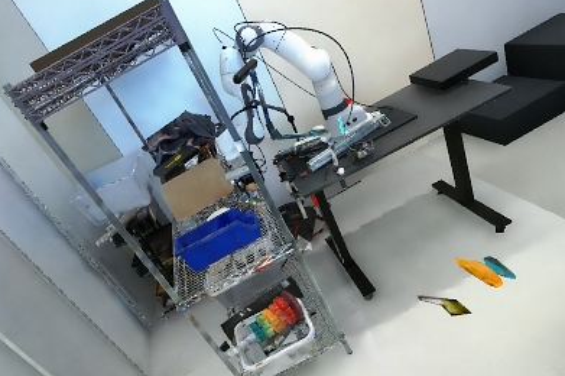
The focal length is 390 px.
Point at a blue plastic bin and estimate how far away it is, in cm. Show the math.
Pixel: (239, 235)
Endpoints: (182, 257), (256, 216)
Apparent size = √((256 − 182)² + (257 − 216)²) = 85 px
Real size ≈ 36.4 cm
Distance = focal length × real size ÷ apparent size = 390 × 36.4 ÷ 85 = 167.0 cm
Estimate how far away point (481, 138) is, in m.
2.778
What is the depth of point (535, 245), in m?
1.881
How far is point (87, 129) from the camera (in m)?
2.495
